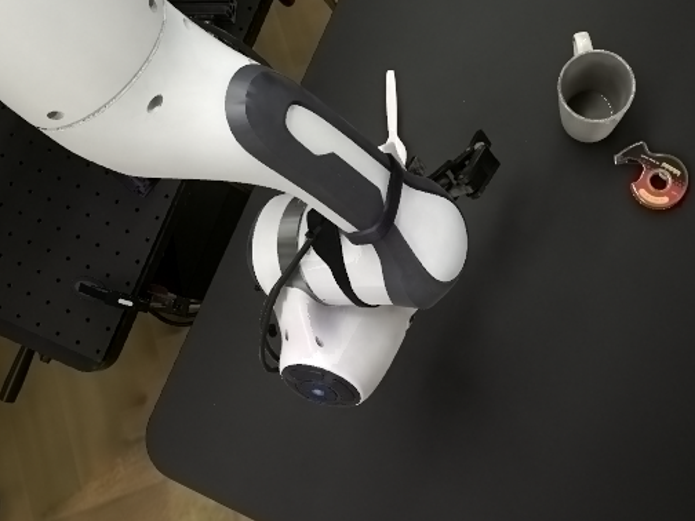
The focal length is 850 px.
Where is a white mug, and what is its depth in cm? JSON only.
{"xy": [583, 82], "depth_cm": 103.8}
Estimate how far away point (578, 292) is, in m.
1.028
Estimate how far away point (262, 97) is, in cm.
51.9
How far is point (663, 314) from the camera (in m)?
1.010
